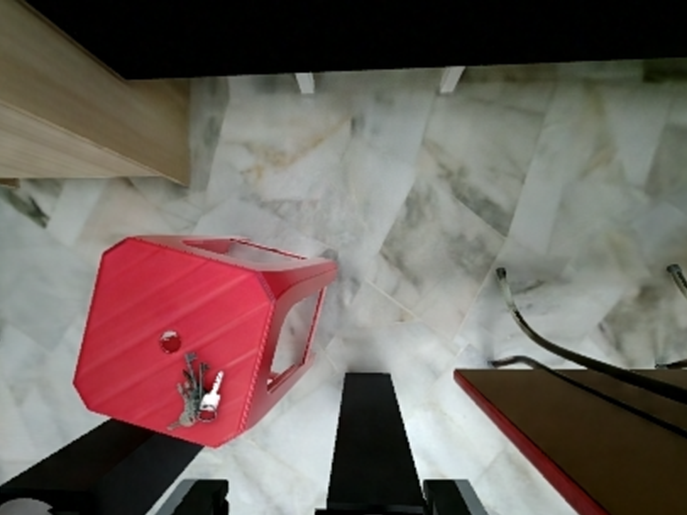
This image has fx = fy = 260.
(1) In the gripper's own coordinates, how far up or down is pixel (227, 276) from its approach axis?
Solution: up: 61 mm
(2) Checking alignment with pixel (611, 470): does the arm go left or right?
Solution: right
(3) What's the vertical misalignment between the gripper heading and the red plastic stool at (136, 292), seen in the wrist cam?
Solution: up: 38 mm
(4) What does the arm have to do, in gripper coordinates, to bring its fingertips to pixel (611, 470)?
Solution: right: 267 mm; down: 121 mm; forward: 163 mm
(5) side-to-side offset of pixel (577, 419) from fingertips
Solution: right: 316 mm
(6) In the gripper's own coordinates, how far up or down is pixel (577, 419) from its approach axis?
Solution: down: 127 mm
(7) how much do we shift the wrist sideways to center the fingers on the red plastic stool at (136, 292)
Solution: left: 306 mm
